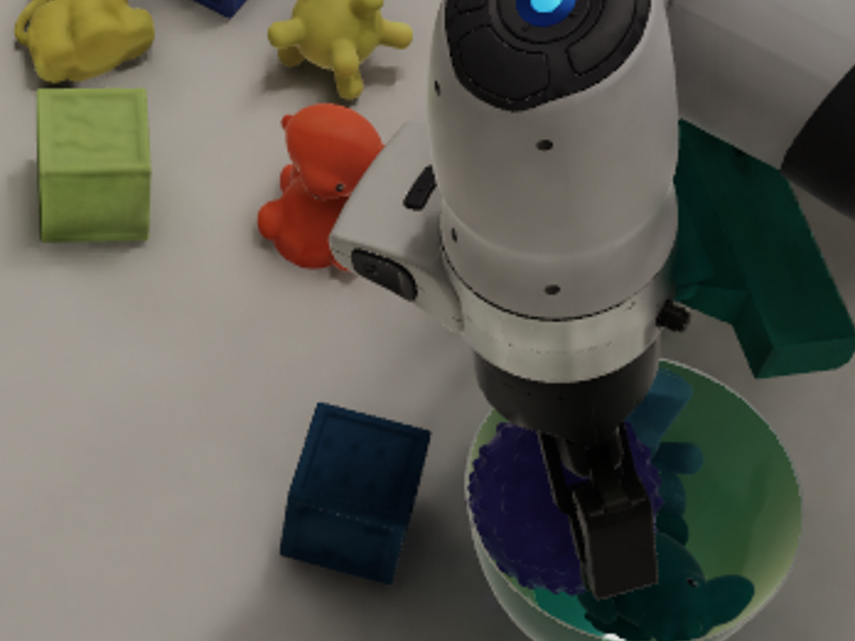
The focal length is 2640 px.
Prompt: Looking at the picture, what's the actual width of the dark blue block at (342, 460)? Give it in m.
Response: roughly 0.06 meters

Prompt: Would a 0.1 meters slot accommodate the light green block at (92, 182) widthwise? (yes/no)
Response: yes

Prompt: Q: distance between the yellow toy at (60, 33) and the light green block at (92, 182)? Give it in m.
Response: roughly 0.12 meters

